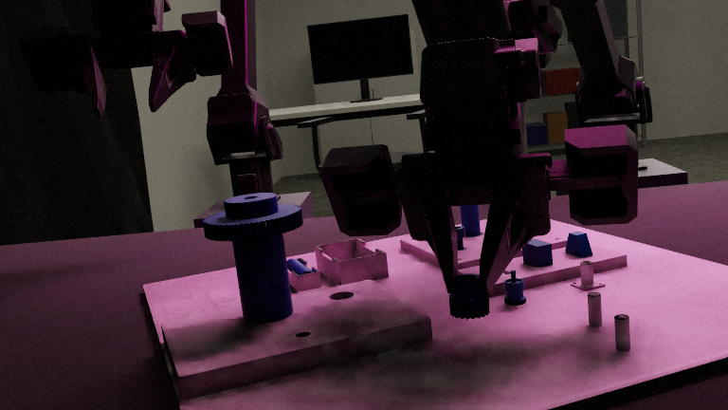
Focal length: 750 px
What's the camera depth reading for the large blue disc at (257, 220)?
45.3 centimetres
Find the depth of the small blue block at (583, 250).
56.0 centimetres
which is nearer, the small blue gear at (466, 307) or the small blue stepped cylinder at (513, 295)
The small blue gear
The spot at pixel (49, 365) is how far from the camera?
50.0 centimetres
